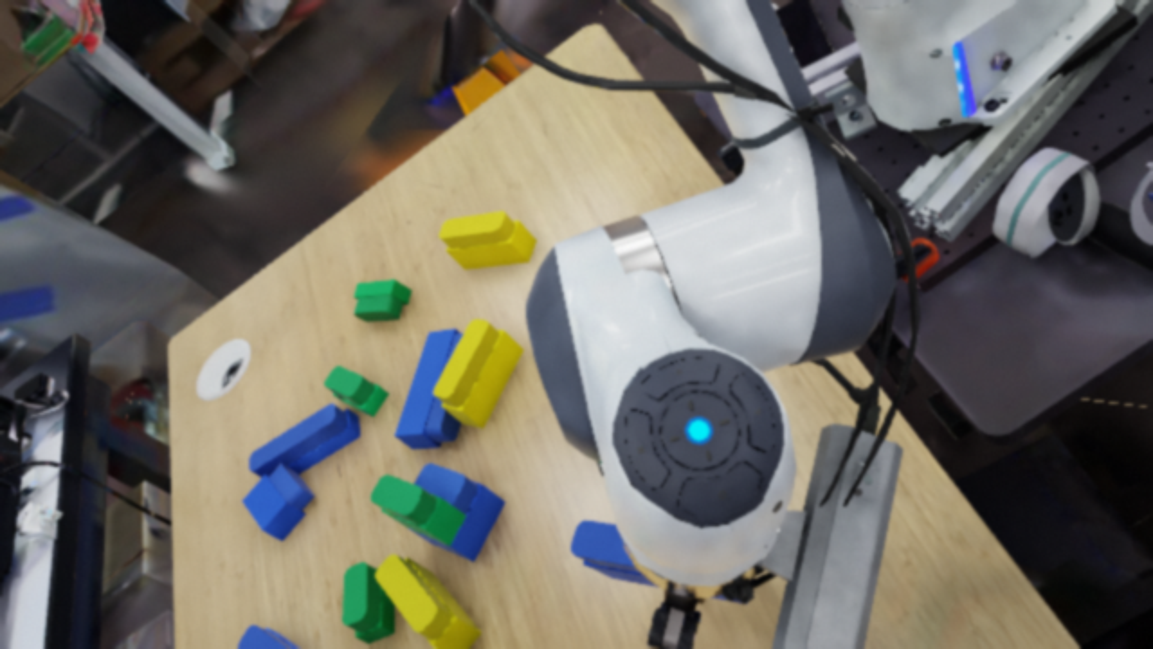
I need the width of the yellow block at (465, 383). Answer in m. 0.065 meters.
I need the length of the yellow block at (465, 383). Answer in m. 0.100 meters.
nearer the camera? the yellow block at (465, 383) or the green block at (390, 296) The yellow block.
